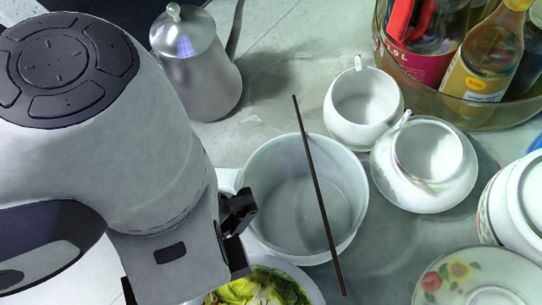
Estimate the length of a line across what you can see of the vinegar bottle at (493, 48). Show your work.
Actual size ≈ 6.6 cm
Opposite edges: (466, 35), (519, 62)
Apparent size = √((519 - 466)² + (62 - 35)²) = 59 px
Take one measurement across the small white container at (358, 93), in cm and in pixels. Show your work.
Actual size ≈ 9.7 cm
Opposite edges: (332, 82), (389, 129)
Apparent size = √((389 - 332)² + (129 - 82)²) = 74 px
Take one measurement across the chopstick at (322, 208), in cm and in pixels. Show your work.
Actual size ≈ 25.0 cm
Opposite edges: (294, 95), (344, 296)
Apparent size = √((344 - 294)² + (296 - 95)²) = 207 px
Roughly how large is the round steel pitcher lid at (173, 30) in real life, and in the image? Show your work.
Actual size ≈ 8.5 cm
Opposite edges: (150, 28), (215, 36)
Apparent size = √((215 - 150)² + (36 - 28)²) = 65 px
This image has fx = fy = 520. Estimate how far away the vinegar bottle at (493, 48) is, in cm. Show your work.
Depth = focal length × actual size / apparent size = 520 × 6.6 / 59 = 58.2 cm
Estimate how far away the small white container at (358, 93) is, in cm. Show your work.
Depth = focal length × actual size / apparent size = 520 × 9.7 / 74 = 68.2 cm
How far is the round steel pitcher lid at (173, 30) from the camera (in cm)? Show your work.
Depth = focal length × actual size / apparent size = 520 × 8.5 / 65 = 68.0 cm
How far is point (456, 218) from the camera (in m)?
0.67
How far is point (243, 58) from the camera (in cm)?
81.1
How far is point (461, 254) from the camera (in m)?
0.56
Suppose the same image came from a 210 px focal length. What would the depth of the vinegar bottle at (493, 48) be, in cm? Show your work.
Depth = focal length × actual size / apparent size = 210 × 6.6 / 59 = 23.5 cm
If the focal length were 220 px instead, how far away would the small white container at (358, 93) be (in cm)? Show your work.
Depth = focal length × actual size / apparent size = 220 × 9.7 / 74 = 28.8 cm
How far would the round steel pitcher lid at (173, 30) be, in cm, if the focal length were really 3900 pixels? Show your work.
Depth = focal length × actual size / apparent size = 3900 × 8.5 / 65 = 510.0 cm
